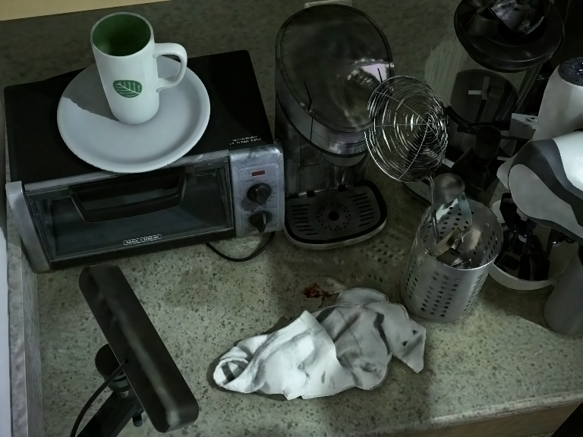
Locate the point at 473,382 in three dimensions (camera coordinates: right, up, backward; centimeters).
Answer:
(27.2, -24.6, -129.9)

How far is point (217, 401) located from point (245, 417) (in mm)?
48

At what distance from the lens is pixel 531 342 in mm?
1336

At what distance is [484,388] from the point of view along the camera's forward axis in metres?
1.294

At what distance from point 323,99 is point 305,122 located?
41 mm

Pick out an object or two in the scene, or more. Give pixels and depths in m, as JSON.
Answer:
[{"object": "white plate", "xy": [86, 121], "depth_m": 1.264}, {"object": "silver round strainer", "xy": [446, 118], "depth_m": 1.203}, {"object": "coffee maker drip plate", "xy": [312, 212], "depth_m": 1.424}, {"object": "white cloth", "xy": [326, 359], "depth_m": 1.258}, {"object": "silver utensil holder", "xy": [427, 308], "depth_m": 1.315}, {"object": "tall white mug", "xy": [129, 52], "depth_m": 1.238}]

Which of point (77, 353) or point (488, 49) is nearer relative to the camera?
point (488, 49)

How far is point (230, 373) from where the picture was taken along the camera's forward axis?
1.291 meters

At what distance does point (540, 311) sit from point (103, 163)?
0.708 m

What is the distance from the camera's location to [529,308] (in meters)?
1.367

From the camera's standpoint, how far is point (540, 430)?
154.3 cm

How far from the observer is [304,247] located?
140.7 cm

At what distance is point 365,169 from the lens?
4.730 ft

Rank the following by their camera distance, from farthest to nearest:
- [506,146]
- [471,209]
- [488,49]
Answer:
[506,146] → [471,209] → [488,49]

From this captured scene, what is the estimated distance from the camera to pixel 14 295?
4.063 ft

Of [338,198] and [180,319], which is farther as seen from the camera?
[338,198]

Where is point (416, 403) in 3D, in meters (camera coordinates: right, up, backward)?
(0.184, -0.274, -1.279)

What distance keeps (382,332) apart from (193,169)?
0.371m
